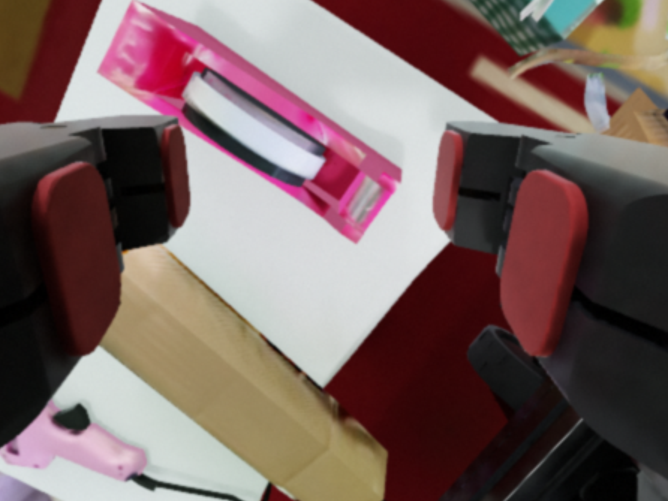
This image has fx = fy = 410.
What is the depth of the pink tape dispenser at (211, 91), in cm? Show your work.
Physical size ≈ 16.8 cm
Opposite edges: (117, 29), (383, 205)
Apparent size = √((383 − 117)² + (205 − 29)²) = 319 px
Distance from the camera = focal length × physical size / apparent size = 410 × 16.8 / 319 = 21.6 cm
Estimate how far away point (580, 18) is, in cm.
36.7
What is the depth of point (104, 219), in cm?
8.6
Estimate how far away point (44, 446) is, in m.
0.363
